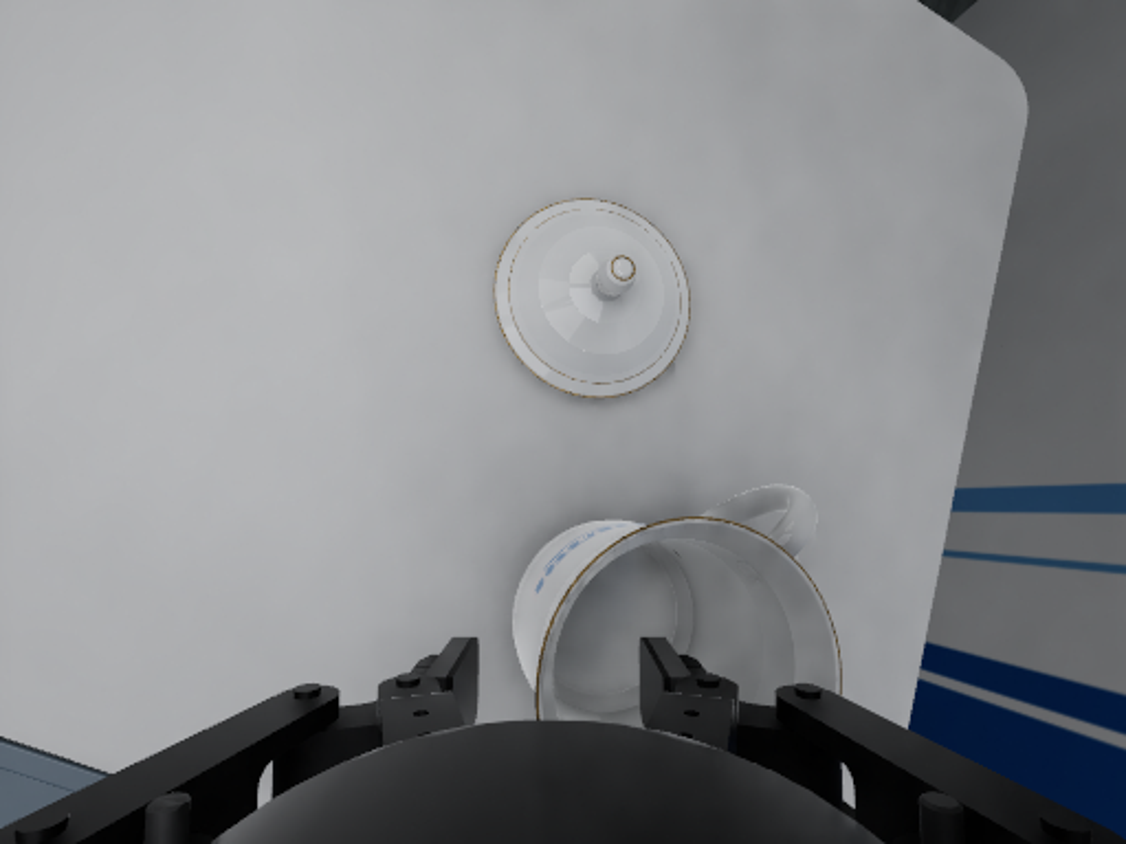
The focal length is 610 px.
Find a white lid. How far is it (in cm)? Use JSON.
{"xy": [566, 284], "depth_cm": 25.4}
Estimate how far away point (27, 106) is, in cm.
23.3
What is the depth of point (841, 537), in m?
0.293
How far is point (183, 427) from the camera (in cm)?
23.4
